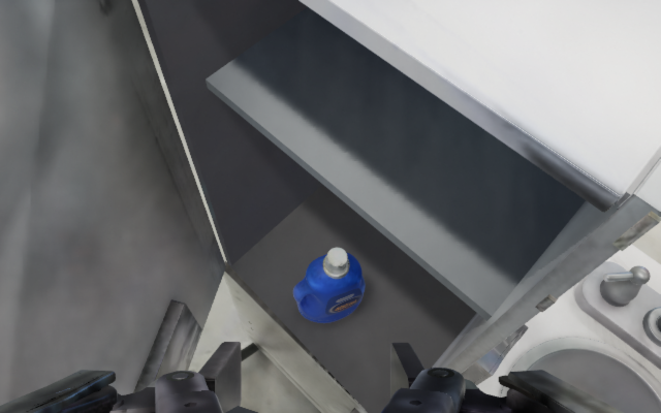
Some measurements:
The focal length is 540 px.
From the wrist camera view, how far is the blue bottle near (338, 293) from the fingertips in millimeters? 338
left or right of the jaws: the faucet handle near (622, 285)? right
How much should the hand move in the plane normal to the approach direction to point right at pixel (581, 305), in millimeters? right: 248 and down: 45
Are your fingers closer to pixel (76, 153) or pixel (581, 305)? pixel (76, 153)
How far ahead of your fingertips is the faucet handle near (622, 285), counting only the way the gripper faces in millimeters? 309
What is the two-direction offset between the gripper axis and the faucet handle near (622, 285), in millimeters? right: 270 and down: 21
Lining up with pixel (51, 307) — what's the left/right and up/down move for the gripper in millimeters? left: 140 and up: 2
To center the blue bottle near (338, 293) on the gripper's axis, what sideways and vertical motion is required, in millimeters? right: 12 and down: 34
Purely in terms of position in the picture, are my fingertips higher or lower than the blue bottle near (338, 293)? lower
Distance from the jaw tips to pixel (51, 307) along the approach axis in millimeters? 97
